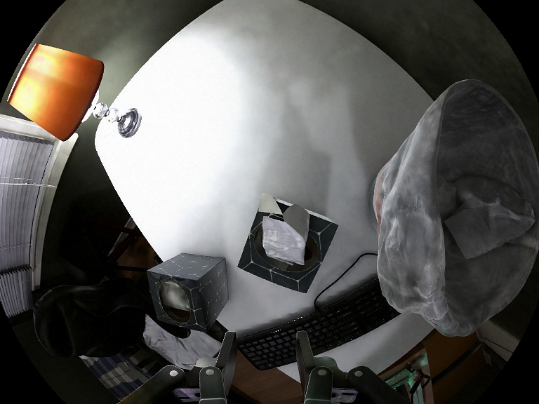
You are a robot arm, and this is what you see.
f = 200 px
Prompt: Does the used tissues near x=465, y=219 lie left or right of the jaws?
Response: Right.

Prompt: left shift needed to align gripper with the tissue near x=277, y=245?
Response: Nope.

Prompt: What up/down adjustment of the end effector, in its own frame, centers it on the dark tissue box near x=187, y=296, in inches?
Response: 2.5 in down.

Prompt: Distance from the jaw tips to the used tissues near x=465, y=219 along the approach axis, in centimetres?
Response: 5.9 cm.

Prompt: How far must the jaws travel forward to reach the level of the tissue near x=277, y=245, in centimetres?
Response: 12.0 cm.

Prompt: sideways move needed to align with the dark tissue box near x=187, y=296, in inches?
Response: 5.3 in to the left.

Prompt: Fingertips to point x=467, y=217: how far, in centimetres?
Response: 28.9 cm.

